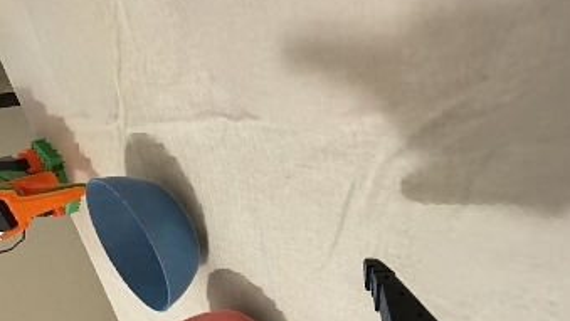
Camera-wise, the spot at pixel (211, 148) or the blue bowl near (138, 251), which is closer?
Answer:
The spot at pixel (211, 148).
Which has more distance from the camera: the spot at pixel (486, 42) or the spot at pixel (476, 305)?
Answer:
The spot at pixel (476, 305).
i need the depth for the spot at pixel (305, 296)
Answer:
22.4 cm.
